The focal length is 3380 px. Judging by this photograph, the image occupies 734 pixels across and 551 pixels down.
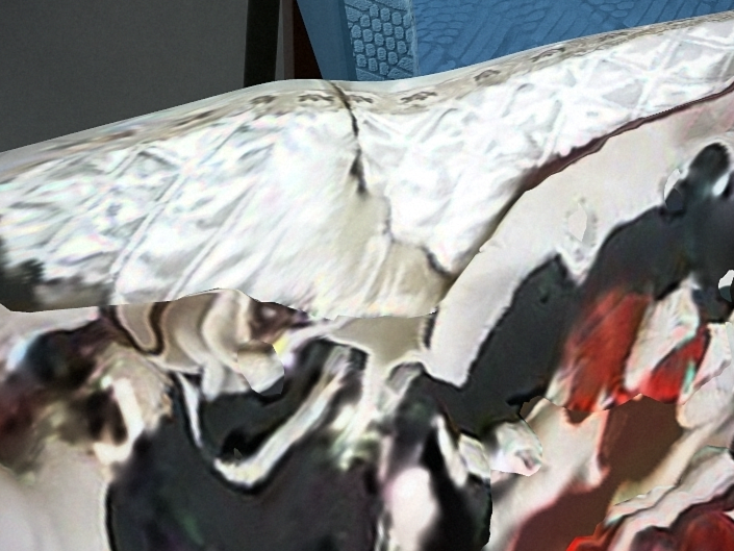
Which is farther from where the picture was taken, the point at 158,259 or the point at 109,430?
the point at 158,259

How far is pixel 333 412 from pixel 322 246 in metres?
0.174

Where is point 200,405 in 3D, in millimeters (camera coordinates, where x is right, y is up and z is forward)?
(-109, -86, 2221)

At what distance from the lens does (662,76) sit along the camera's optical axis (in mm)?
2466

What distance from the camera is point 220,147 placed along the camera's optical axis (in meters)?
2.397

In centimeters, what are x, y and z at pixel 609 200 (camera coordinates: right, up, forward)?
(17.0, 5.3, 236.9)

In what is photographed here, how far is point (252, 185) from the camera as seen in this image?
2.374m

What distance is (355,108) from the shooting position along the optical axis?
2430 millimetres

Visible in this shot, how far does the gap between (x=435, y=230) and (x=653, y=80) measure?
0.734 feet

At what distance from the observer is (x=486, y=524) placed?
217.6 cm

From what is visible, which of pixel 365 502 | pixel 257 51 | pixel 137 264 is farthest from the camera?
pixel 257 51

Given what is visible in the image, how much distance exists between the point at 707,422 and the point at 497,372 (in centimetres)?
14.4

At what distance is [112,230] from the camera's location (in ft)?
7.684

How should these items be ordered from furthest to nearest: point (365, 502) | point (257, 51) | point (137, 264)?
point (257, 51)
point (137, 264)
point (365, 502)

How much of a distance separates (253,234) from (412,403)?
21.8cm

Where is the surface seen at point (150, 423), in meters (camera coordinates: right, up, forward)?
(-0.140, -0.096, 2.189)

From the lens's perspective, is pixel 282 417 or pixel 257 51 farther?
pixel 257 51

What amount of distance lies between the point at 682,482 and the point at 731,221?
0.222 meters

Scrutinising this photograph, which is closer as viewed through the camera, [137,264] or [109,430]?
[109,430]

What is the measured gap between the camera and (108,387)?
7.207 ft

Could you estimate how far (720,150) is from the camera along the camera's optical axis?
237.0 centimetres

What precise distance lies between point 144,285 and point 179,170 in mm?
107

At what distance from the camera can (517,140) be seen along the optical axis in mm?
2414
